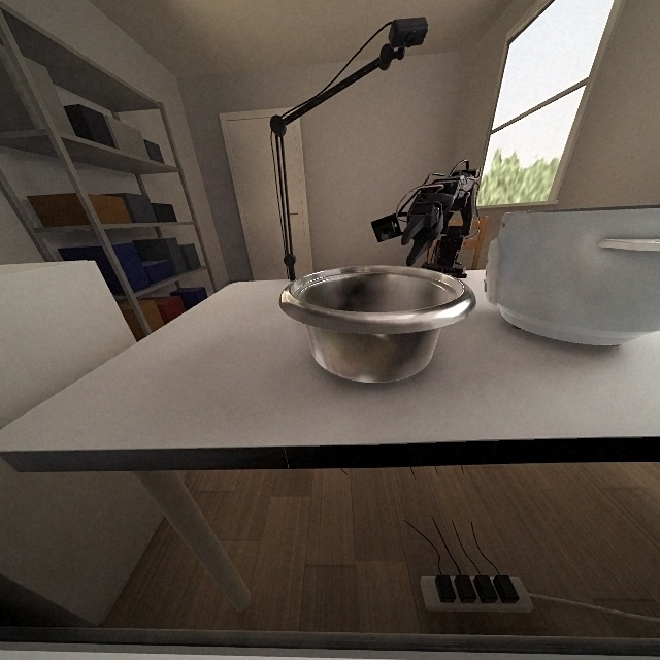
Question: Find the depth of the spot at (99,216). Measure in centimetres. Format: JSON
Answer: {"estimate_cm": 134.5}

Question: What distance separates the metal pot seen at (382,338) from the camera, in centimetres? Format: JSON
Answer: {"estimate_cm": 21.3}

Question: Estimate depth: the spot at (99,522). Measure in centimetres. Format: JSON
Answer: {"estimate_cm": 56.2}

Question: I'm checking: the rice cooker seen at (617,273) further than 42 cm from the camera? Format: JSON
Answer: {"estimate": false}

